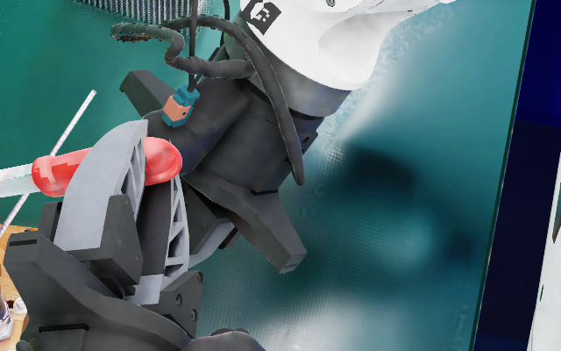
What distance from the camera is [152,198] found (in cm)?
82.2

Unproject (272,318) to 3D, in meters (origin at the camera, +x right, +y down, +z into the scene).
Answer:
(-0.005, 0.086, 1.091)

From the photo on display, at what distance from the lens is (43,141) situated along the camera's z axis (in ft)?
3.759

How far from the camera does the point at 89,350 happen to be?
73.6cm

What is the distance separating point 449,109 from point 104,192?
0.438m

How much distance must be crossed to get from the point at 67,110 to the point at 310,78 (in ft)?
0.847

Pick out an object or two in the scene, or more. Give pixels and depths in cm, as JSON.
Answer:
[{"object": "rod", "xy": [81, 110], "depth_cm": 106.8}]

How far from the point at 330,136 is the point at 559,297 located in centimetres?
60.0

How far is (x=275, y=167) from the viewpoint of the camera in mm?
987

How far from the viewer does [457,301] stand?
110.0 cm

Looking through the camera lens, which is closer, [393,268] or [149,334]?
[149,334]

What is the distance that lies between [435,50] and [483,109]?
53 millimetres

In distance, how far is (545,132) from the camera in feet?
5.024

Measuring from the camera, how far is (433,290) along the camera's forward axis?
43.41 inches

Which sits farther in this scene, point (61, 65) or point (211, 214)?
point (61, 65)

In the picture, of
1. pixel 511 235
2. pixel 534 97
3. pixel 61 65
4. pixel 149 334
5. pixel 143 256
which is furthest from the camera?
pixel 511 235

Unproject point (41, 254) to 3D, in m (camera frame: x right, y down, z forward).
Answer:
(-0.095, 0.031, 0.718)

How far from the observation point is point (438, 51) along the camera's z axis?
1187 millimetres
